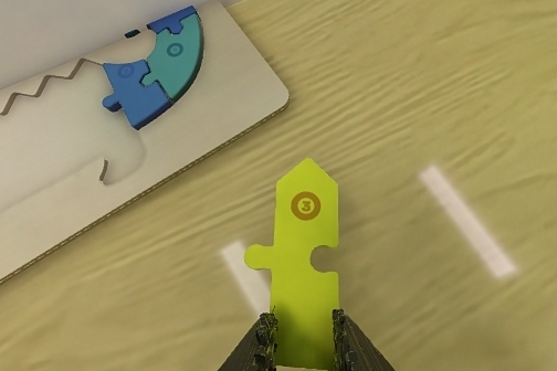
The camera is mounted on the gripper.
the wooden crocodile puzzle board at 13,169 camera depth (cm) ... 17.2
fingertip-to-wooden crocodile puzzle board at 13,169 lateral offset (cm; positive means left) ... 16.7
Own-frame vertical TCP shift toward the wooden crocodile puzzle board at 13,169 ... up
